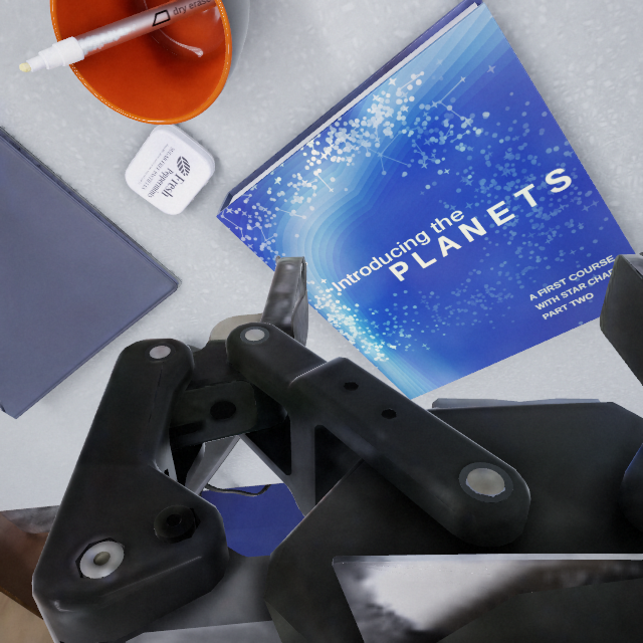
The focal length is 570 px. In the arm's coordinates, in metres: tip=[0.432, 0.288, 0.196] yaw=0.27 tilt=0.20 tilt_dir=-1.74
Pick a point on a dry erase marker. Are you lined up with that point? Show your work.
Dry erase marker: at (56, 51)
Going straight down, the gripper lands at: (429, 63)
Error right in the image ≈ -0.180 m
Error up in the image ≈ 0.022 m
Image right, in the arm's axes = (cos(yaw), sin(yaw)) = (cos(0.27), sin(0.27)) = (0.964, 0.267)
Image up, in the arm's axes = (-sin(yaw), cos(yaw)) = (-0.267, 0.964)
Move = error right · image right + error up · image up = -0.180 · (0.964, 0.267) + 0.022 · (-0.267, 0.964) = (-0.179, -0.027) m
New position = tip + move = (0.432, 0.288) + (-0.179, -0.027) = (0.253, 0.261) m
Length of the move = √((-0.179)² + (-0.027)²) = 0.181 m
Lined up (within 0.02 m)? 0.181 ≥ 0.02, so no
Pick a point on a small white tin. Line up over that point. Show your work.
Small white tin: at (152, 169)
Going straight down, the gripper lands at: (429, 63)
Error right in the image ≈ -0.184 m
Error up in the image ≈ -0.080 m
Image right, in the arm's axes = (cos(yaw), sin(yaw)) = (cos(0.27), sin(0.27)) = (0.964, 0.267)
Image up, in the arm's axes = (-sin(yaw), cos(yaw)) = (-0.267, 0.964)
Move = error right · image right + error up · image up = -0.184 · (0.964, 0.267) + (-0.080) · (-0.267, 0.964) = (-0.156, -0.126) m
New position = tip + move = (0.432, 0.288) + (-0.156, -0.126) = (0.276, 0.162) m
Length of the move = √((-0.156)² + (-0.126)²) = 0.201 m
Lined up before the move (within 0.02 m)? 0.201 ≥ 0.02, so no
